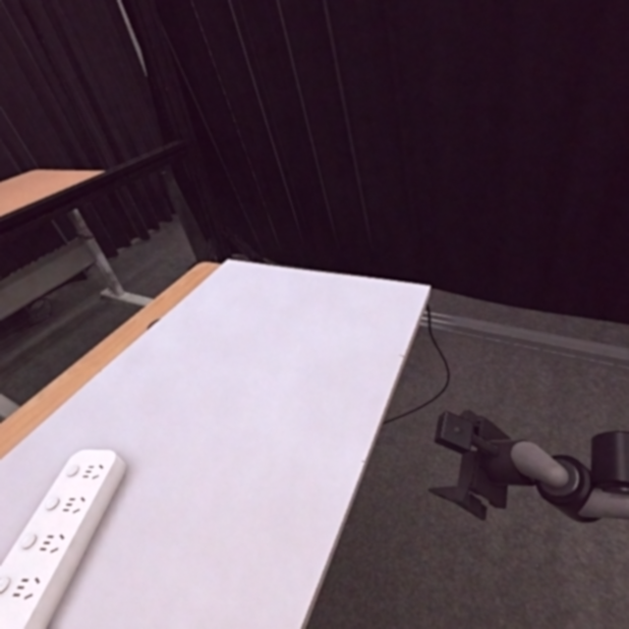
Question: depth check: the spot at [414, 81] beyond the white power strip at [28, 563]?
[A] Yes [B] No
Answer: A

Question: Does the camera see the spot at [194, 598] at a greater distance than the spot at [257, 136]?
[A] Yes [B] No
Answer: B

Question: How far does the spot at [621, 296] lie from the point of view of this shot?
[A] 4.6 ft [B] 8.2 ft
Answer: A

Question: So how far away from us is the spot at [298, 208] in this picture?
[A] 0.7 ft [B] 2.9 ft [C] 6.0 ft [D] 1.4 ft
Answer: C

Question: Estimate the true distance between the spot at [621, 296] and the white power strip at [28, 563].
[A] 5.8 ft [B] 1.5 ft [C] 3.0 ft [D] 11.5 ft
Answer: A

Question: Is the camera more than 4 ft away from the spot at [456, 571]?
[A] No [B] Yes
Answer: A

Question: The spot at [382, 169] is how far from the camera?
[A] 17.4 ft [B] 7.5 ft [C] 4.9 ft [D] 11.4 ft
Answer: C

